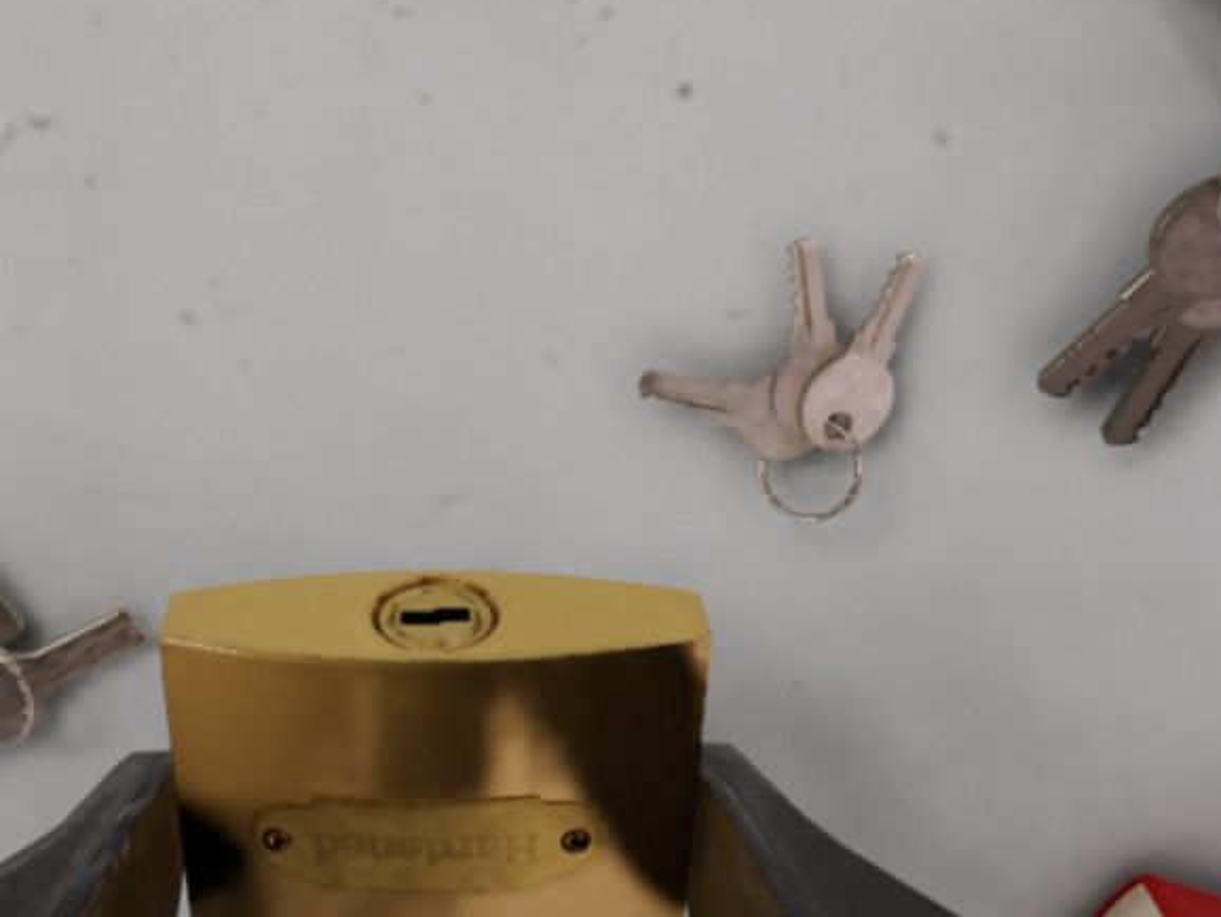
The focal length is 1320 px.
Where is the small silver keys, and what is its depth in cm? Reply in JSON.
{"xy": [763, 408], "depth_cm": 20.1}
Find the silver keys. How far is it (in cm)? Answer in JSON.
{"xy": [17, 685], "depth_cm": 22.6}
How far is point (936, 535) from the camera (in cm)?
21.6
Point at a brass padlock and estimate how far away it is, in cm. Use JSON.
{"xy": [336, 774], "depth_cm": 13.8}
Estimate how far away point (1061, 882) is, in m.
0.249
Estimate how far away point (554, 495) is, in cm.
21.3
